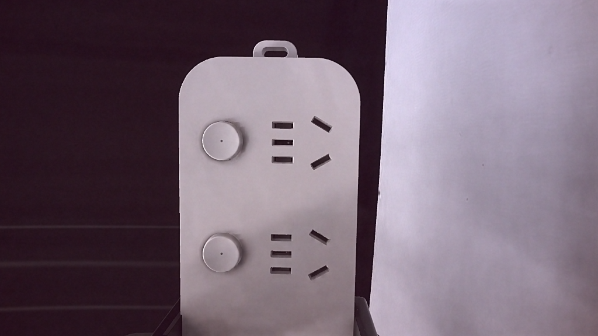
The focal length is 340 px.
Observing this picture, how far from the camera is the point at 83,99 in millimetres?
1211

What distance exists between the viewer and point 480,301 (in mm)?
198

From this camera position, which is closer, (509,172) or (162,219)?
(509,172)

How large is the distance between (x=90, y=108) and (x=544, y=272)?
1377 millimetres

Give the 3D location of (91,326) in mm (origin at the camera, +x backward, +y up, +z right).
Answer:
(-1389, -647, -847)

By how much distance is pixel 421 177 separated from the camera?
0.264 meters

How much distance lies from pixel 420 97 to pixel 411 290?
15.6 cm

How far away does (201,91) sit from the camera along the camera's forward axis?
4.89 inches

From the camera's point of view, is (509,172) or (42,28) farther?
(42,28)

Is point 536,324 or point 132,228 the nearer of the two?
point 536,324

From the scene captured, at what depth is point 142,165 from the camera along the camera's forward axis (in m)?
1.250

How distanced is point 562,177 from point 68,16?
1379 mm

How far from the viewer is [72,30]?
1149mm

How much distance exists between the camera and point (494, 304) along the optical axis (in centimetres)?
18.7

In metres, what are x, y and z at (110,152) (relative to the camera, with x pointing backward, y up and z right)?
(-1.243, 0.056, -0.689)

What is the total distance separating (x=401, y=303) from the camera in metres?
0.295

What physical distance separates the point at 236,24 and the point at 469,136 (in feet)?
3.738
